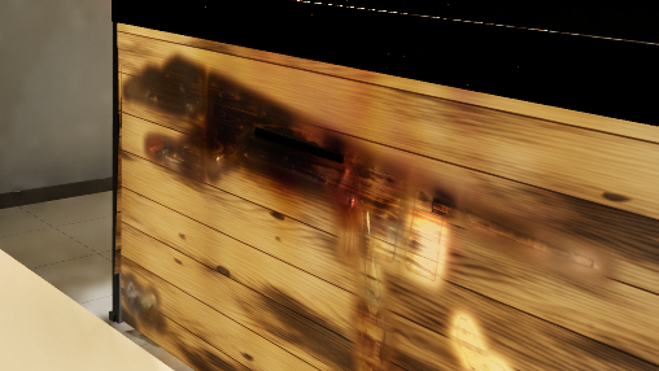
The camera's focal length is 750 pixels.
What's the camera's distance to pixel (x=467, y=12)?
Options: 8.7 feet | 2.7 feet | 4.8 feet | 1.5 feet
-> 4.8 feet
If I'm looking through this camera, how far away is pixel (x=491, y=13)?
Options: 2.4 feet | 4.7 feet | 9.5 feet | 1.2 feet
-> 4.7 feet
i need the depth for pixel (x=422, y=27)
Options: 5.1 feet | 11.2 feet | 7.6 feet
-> 5.1 feet
